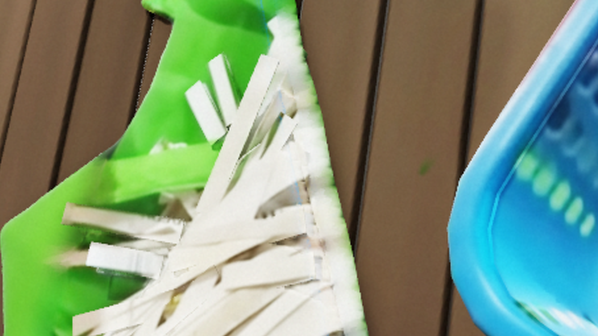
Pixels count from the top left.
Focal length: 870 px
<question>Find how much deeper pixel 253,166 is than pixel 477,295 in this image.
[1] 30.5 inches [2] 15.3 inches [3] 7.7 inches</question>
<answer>[3] 7.7 inches</answer>
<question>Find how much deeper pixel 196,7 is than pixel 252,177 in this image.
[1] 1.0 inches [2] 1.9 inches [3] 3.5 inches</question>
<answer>[3] 3.5 inches</answer>
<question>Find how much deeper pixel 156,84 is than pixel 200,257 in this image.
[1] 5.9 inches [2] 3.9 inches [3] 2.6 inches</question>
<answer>[2] 3.9 inches</answer>
